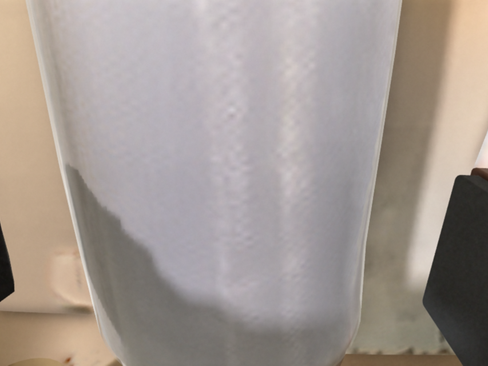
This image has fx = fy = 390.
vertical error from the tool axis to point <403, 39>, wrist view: 3.0 centimetres up
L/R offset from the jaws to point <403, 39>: 5.6 centimetres right
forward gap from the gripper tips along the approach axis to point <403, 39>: 7.9 centimetres
